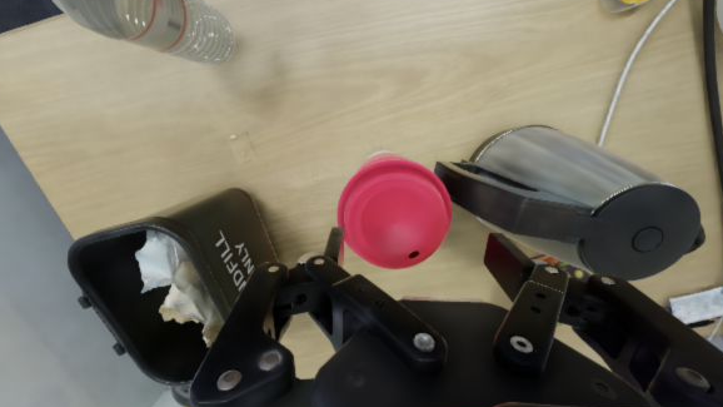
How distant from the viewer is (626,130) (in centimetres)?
34.2

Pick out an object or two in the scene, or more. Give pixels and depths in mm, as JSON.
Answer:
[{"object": "red cup lid", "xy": [414, 224], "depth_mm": 205}, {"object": "clear water bottle", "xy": [140, 3], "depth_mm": 190}]

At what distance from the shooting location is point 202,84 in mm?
341

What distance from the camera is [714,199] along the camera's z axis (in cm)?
36.8

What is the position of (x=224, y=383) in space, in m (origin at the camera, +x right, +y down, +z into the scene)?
(-0.032, 0.042, 0.061)

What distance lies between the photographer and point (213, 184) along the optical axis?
38.5cm

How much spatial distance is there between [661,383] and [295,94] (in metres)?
0.370

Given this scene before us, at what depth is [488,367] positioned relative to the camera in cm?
6.9

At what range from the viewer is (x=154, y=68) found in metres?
0.337

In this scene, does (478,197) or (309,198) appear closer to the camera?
(478,197)

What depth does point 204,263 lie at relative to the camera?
24.3 cm

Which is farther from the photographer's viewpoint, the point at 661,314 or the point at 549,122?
the point at 549,122

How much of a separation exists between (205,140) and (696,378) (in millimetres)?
444

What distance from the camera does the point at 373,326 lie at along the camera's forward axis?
0.077 m

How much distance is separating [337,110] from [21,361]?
629 mm

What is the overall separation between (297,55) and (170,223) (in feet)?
0.787

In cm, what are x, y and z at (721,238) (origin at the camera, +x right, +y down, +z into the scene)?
(52.8, 5.1, 38.6)

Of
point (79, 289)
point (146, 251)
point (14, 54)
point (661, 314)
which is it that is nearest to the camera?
point (661, 314)
